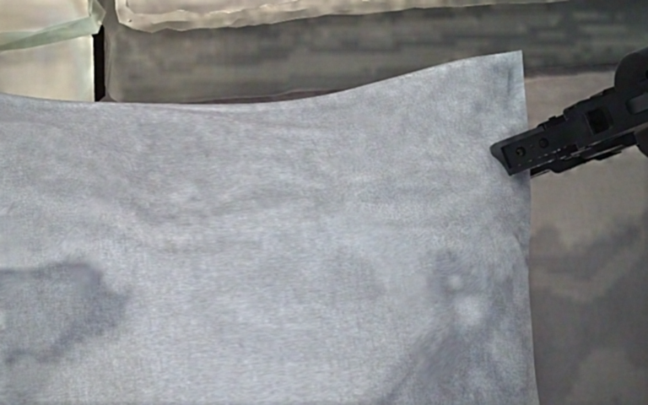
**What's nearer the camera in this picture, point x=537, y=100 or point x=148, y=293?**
Point x=148, y=293.

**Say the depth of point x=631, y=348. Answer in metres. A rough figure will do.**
1.4 m.

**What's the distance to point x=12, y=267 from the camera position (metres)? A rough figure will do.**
1.1 m.

